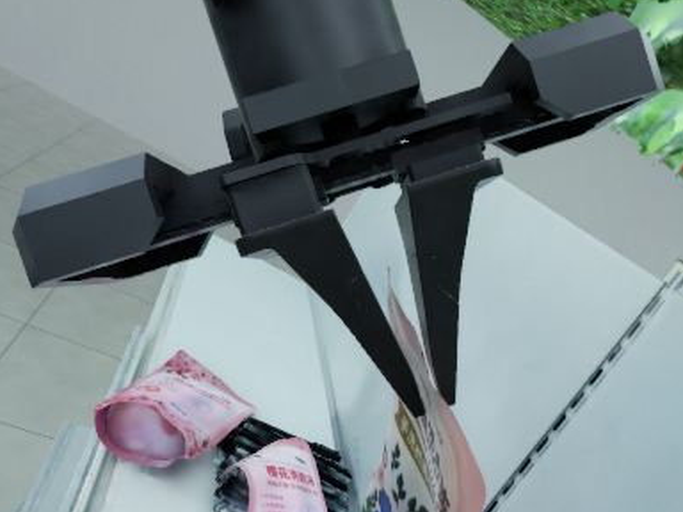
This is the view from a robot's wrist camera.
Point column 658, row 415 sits 385 millimeters from the camera.
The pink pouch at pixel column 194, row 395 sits 700 millimeters from the camera.
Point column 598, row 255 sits 520 millimeters from the camera.
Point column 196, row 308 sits 965 millimeters from the camera.
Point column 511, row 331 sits 585 millimeters from the camera.
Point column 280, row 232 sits 160 millimeters from the camera.
